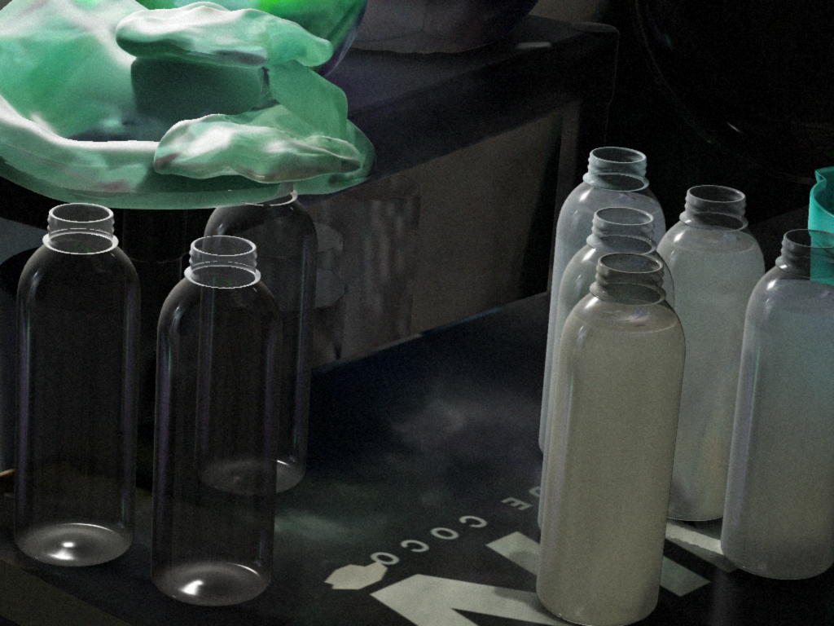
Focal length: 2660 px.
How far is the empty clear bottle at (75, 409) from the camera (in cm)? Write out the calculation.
Real size ≈ 20.4 cm
Edges: (71, 566), (82, 202)
Size in pixels = √((82 - 71)² + (566 - 202)²) = 364 px
Depth = focal length · real size / size in pixels = 2660 · 20.4 / 364 = 149.1 cm
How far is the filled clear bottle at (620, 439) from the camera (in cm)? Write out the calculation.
Real size ≈ 6.8 cm
Edges: (550, 433), (675, 445)
Size in pixels = √((675 - 550)² + (445 - 433)²) = 126 px
Depth = focal length · real size / size in pixels = 2660 · 6.8 / 126 = 143.6 cm
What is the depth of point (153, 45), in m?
1.61
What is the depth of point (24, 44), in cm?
171.2
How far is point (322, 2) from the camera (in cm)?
174.7
